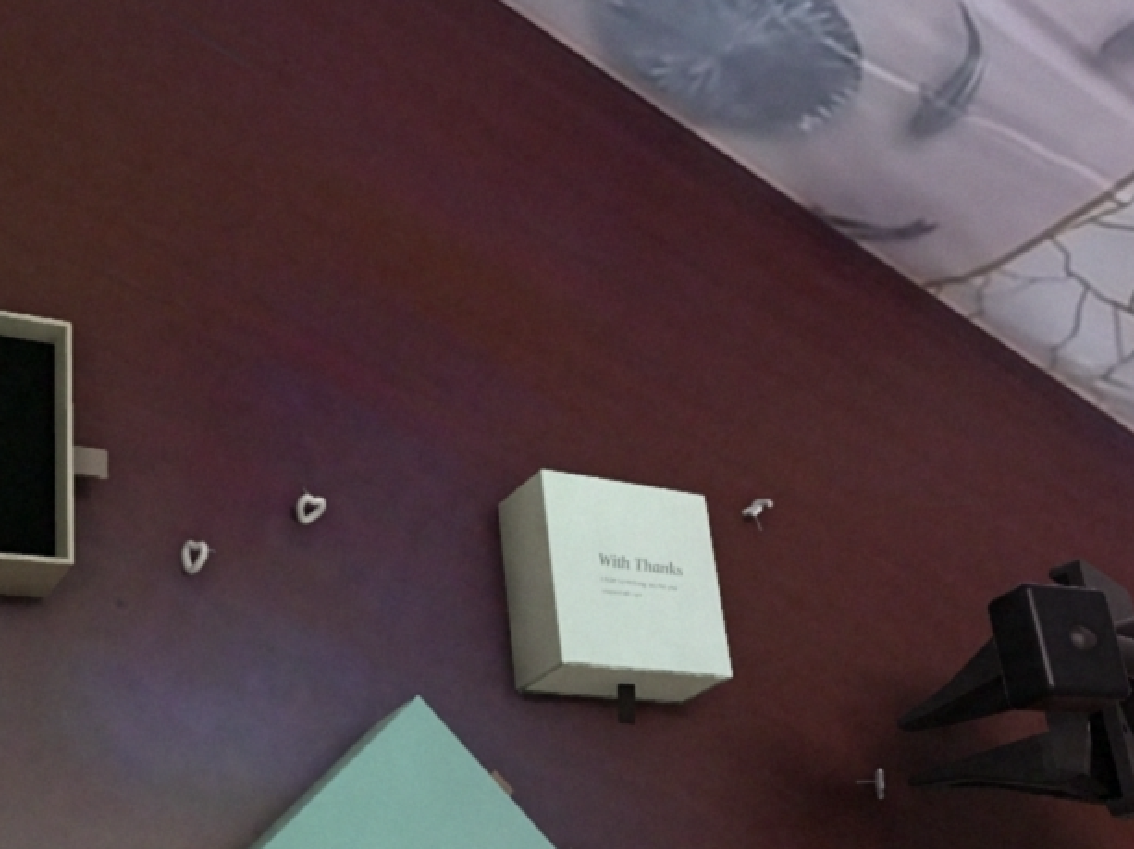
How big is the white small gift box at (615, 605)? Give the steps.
Real size ≈ 9.7 cm
Endpoints: (604, 479), (627, 722)
Apparent size = √((627 - 604)² + (722 - 479)²) = 244 px
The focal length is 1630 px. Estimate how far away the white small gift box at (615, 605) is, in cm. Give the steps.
Distance from the camera = focal length · real size / apparent size = 1630 · 9.7 / 244 = 64.8 cm
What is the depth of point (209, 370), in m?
0.610
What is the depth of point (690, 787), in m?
0.658
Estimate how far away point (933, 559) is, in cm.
80.1
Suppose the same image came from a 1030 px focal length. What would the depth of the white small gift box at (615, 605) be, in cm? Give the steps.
Distance from the camera = focal length · real size / apparent size = 1030 · 9.7 / 244 = 40.9 cm
